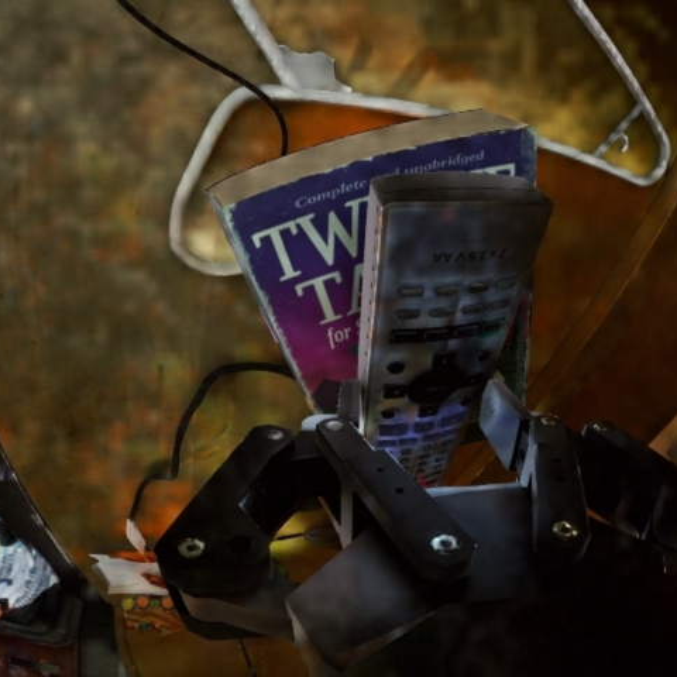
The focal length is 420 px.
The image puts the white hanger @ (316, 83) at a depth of 156 mm.
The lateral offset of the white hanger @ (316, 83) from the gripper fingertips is 42 mm to the left.
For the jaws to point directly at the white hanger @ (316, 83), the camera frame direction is up.
